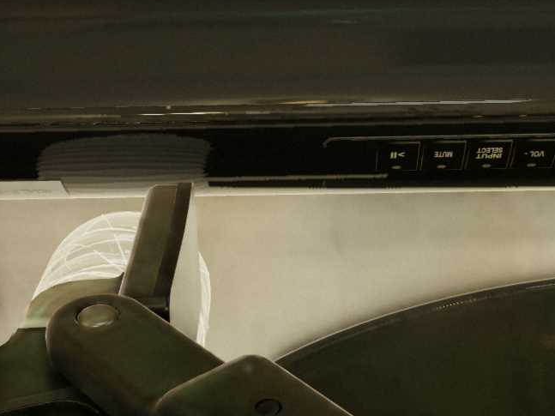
### Which has the larger distance to the camera, the spot at (197, 406) or the spot at (58, 203)?
The spot at (58, 203).

### am i right that the spot at (91, 147) is further from camera than the spot at (178, 309)
(Y/N)
Y.

### camera to the spot at (361, 179) distance pls
Roughly is fine.
Around 0.30 m.

### Estimate the distance between the camera and the spot at (3, 166). Roughly is fine.
Around 0.29 m.

### In this picture, how far from the camera is the spot at (262, 155)? Roughly is fine.
Around 0.29 m.

### Give an estimate of the distance between the spot at (91, 147) and the spot at (3, 166). Roughly is fine.
Around 0.03 m.

